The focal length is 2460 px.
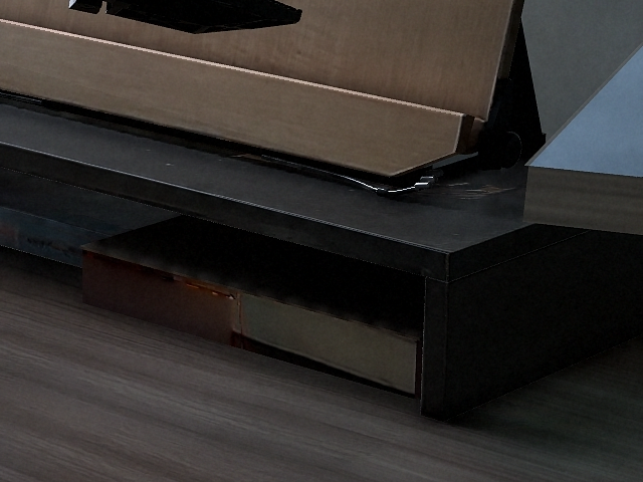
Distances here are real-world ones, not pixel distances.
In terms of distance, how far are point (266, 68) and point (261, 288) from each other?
111mm

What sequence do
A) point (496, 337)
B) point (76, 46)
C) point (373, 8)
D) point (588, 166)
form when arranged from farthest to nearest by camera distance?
point (76, 46), point (373, 8), point (496, 337), point (588, 166)

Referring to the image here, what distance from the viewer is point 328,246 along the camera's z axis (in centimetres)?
104.4

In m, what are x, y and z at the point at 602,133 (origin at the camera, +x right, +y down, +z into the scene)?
(0.090, -0.035, 0.791)

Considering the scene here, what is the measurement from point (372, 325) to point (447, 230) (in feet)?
0.179

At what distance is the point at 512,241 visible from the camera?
1039 mm

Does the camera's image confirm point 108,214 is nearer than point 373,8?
No

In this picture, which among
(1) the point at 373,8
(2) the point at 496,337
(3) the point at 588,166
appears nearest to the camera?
(3) the point at 588,166

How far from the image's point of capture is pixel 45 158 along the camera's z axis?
1143 millimetres

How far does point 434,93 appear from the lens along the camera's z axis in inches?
42.84

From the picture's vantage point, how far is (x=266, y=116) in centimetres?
112.7

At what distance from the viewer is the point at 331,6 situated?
3.693 ft

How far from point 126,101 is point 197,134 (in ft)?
0.130

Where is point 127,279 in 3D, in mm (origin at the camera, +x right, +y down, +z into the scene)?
(-90, 18, 1144)

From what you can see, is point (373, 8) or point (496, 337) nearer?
point (496, 337)

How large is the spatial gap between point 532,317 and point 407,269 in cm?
7.4

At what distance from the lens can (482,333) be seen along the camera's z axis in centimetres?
103.5

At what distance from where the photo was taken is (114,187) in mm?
1119

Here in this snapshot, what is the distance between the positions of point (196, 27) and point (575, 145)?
9.61 inches

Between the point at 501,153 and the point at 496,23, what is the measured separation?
5.7 centimetres

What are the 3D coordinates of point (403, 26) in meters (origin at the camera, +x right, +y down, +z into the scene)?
(0.037, -0.096, 1.101)

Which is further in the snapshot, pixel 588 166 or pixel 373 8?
pixel 373 8

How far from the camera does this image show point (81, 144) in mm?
1161
